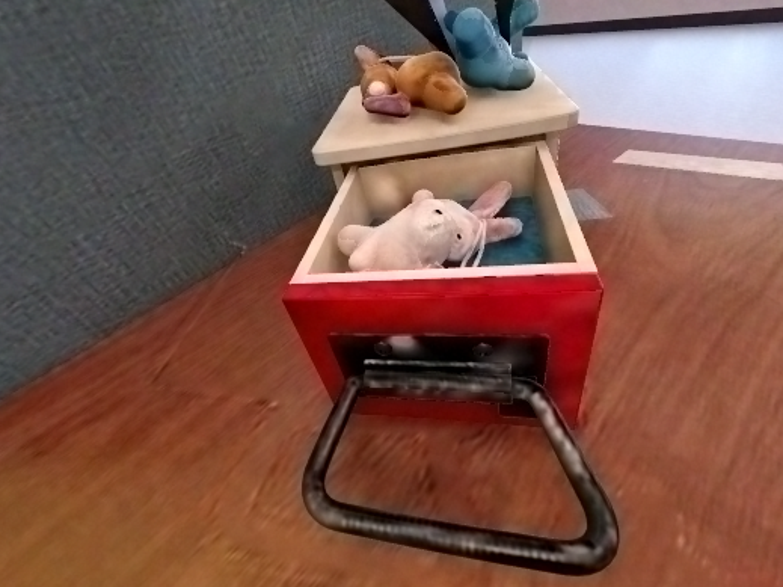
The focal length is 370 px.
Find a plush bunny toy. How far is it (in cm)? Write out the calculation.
Location: (441, 240)
Endpoints: (338, 240), (520, 220)
Apparent size = √((520 - 338)² + (240 - 220)²) = 183 px
Actual size ≈ 9.1 cm
Distance from the camera = focal length × actual size / apparent size = 370 × 9.1 / 183 = 18.4 cm
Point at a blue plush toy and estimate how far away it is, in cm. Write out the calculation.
Location: (474, 59)
Endpoints: (478, 9), (502, 90)
Apparent size = √((502 - 478)² + (90 - 9)²) = 84 px
Actual size ≈ 5.0 cm
Distance from the camera = focal length × actual size / apparent size = 370 × 5.0 / 84 = 22.0 cm
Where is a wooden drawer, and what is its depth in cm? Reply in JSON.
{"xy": [515, 374], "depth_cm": 14.7}
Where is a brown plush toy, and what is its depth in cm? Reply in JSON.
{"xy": [430, 85], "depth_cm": 21.8}
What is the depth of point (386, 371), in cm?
15.5
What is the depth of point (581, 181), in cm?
32.9
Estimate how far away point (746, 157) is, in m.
0.309
